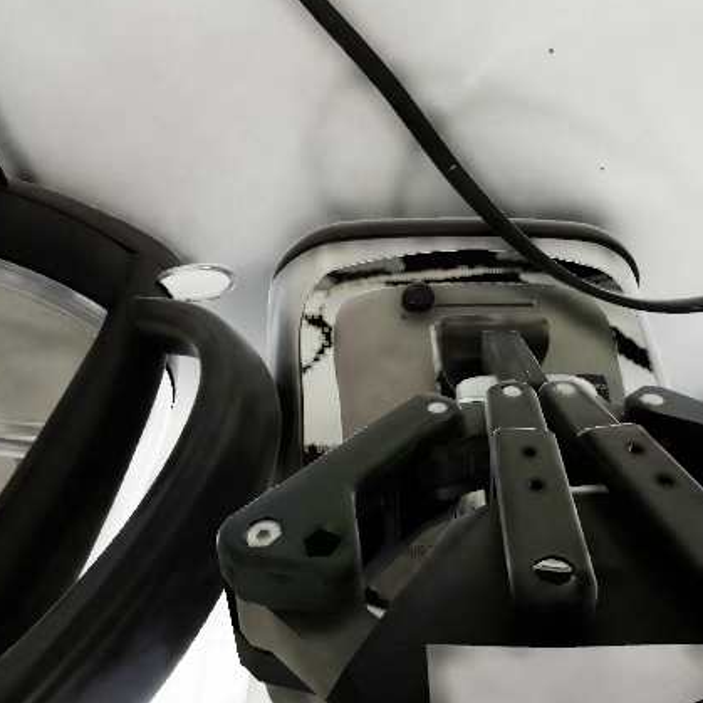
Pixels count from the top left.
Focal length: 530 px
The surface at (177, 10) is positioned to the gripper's left.
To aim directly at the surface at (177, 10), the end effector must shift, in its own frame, up.
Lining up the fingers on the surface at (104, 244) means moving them 153 millimetres left and 24 millimetres up.
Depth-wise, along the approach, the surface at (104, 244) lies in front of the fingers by 66 millimetres.
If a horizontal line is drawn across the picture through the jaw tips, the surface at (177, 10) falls above it.
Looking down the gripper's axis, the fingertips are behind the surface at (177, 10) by 51 millimetres.
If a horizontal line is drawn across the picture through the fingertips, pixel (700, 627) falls below it.
